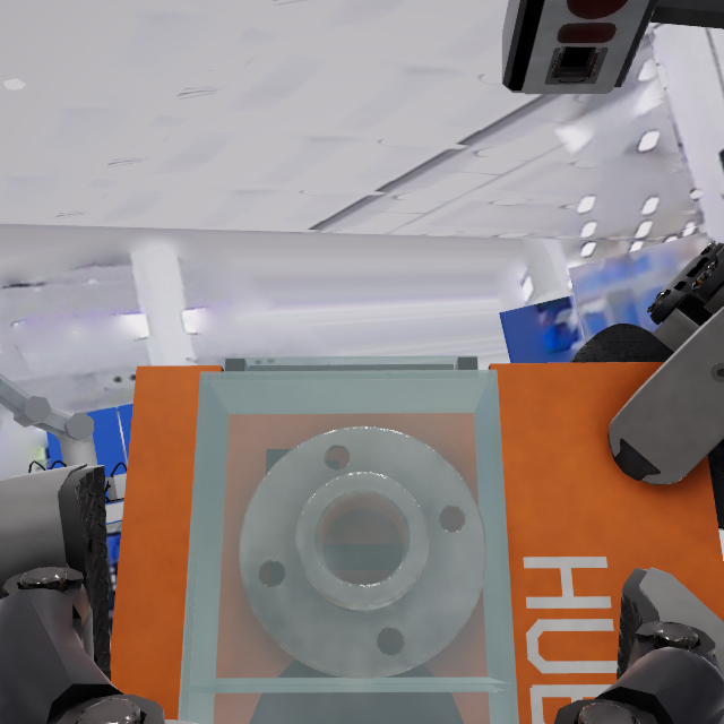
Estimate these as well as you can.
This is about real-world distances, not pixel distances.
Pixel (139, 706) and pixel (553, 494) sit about 14.1 centimeters from each other.
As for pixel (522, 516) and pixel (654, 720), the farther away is pixel (522, 516).
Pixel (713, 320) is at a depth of 18.5 centimeters.
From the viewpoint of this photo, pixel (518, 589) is 18.7 centimeters away.
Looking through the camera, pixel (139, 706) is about 7.0 centimeters away.
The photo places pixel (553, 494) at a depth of 19.4 centimeters.
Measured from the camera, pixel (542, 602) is 18.6 centimeters away.
